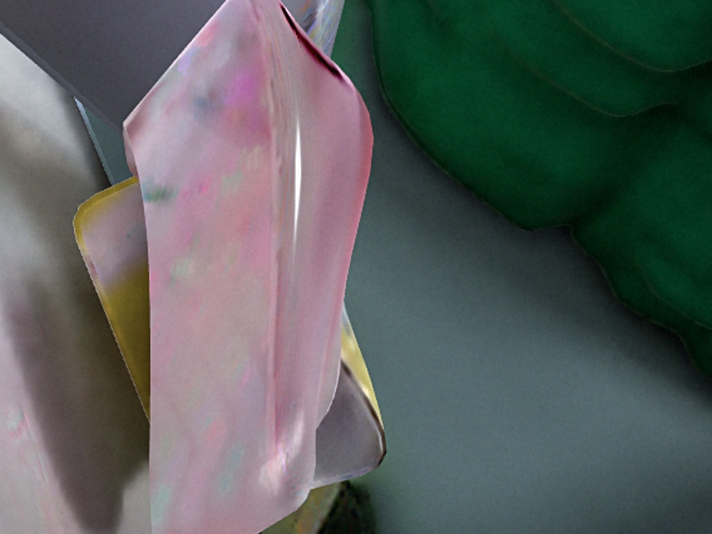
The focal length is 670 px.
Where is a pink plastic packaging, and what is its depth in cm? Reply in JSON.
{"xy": [296, 174], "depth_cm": 9.8}
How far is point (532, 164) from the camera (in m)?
0.24
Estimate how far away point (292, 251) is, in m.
0.10
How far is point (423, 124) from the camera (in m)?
0.26
